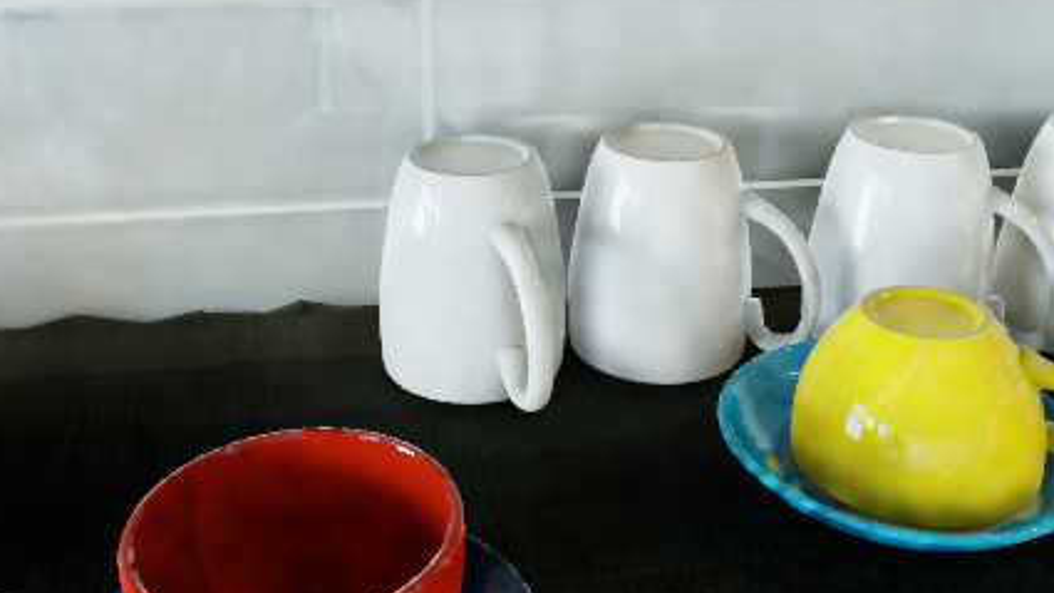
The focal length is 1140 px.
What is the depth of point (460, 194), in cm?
46.6
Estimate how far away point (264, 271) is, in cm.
56.5
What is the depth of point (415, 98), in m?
0.543
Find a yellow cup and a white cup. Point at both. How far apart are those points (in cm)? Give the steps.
Yellow cup: pixel (958, 395), depth ≈ 39.0 cm
White cup: pixel (680, 301), depth ≈ 49.0 cm
Difference across the image ≈ 8.2 cm
Depth difference = 49.0 - 39.0 = 10.0 cm
Distance = √(difference across the image² + depth difference²) = √(8.2² + 10.0²) = 12.9 cm
